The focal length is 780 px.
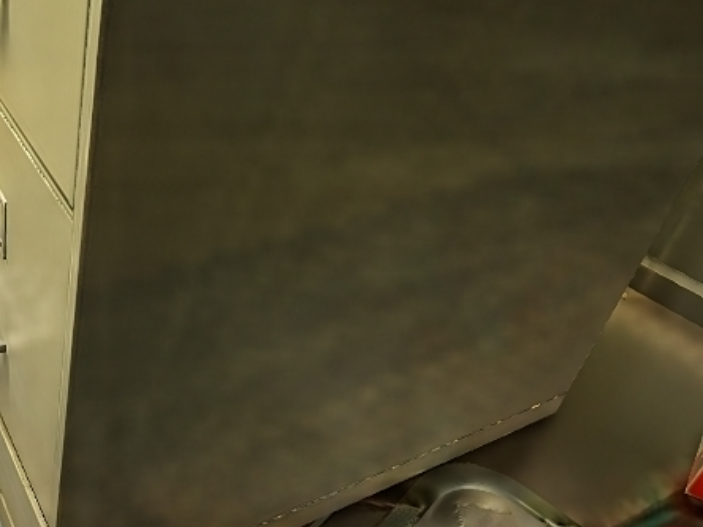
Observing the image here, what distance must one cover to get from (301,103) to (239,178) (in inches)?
2.39

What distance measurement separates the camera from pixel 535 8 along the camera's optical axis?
1.837 feet

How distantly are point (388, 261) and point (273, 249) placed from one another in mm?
128

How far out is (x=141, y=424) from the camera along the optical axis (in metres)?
0.577

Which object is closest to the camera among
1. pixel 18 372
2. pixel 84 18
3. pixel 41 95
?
pixel 84 18

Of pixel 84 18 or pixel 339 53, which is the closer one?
pixel 84 18

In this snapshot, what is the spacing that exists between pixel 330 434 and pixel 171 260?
32.7 cm

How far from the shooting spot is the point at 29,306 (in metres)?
0.562

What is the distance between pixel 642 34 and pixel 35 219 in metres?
0.508

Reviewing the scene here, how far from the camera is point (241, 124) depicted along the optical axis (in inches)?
18.15

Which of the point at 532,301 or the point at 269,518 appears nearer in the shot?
the point at 269,518

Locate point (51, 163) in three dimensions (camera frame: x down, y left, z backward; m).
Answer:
(-0.060, 0.182, -0.460)

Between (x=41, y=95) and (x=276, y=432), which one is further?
(x=276, y=432)

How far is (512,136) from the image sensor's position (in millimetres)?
639

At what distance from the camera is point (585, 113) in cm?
68.4

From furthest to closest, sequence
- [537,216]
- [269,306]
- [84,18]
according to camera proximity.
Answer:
[537,216] > [269,306] > [84,18]

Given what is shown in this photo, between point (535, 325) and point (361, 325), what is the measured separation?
29.4 cm

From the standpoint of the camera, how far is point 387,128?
0.542 meters

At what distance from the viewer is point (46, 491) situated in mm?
612

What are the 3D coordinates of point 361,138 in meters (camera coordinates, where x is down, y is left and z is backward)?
(-0.086, -0.007, -0.532)

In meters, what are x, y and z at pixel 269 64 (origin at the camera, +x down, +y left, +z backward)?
(-0.116, 0.047, -0.447)

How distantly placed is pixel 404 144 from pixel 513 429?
600 mm

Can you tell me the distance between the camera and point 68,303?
18.79 inches
